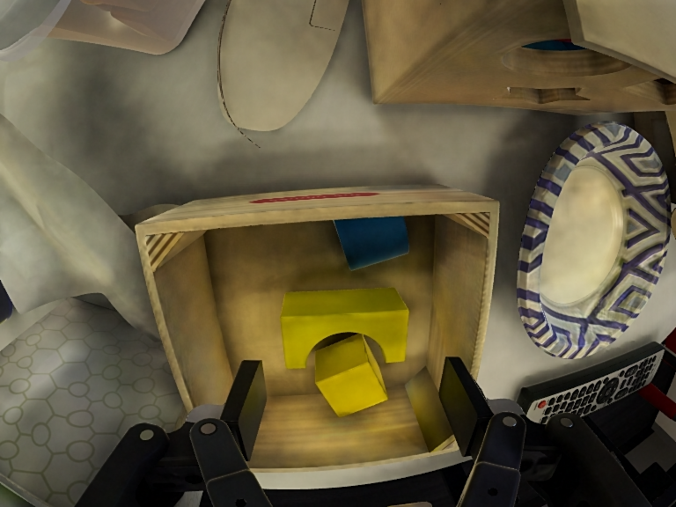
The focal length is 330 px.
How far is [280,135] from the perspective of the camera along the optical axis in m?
0.153

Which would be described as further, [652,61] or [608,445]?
[608,445]

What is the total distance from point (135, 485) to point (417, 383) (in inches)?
6.62

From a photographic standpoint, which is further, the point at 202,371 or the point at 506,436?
the point at 202,371

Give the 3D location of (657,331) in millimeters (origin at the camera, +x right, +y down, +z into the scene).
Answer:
(347, 85, 224)

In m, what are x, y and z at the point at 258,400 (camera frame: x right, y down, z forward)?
(-0.030, 0.055, 0.111)

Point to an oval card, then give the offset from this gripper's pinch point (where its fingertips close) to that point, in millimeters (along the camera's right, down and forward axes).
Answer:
[283,57], offset (-34, -147, 8)

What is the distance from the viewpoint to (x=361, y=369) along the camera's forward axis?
155mm

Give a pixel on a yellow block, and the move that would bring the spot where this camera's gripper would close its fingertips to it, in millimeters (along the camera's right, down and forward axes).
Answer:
[356, 310], offset (2, -23, 17)

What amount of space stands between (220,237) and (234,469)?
0.120 metres

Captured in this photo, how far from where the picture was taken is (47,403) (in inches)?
3.50

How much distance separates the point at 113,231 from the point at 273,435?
133 mm

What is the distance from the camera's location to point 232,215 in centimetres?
10.2

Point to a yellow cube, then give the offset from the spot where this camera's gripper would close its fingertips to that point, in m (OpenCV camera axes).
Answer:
(347, 379), offset (-0.002, 0.015, 0.025)

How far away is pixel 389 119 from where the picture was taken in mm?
154

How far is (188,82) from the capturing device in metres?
0.140

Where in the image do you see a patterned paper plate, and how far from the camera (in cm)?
[621,178], 15.9 cm

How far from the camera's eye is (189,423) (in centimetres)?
8.4

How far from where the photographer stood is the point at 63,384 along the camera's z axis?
0.103 metres

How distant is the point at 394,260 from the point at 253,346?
3.76 inches

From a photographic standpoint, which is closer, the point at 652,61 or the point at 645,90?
the point at 652,61
